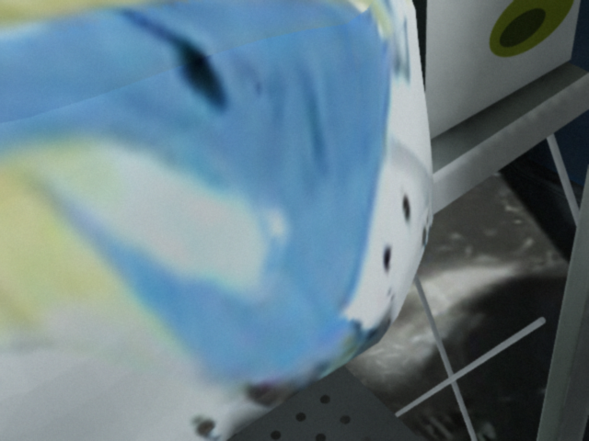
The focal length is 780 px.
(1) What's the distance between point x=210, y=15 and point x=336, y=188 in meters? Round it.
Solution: 0.06 m
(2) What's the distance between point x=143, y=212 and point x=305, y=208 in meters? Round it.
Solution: 0.05 m
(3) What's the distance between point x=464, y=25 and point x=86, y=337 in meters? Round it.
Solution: 0.17 m
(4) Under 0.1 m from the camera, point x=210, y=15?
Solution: nope
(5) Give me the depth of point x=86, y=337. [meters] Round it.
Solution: 0.15 m
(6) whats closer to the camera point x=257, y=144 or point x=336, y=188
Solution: point x=257, y=144
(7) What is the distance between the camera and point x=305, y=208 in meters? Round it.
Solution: 0.19 m
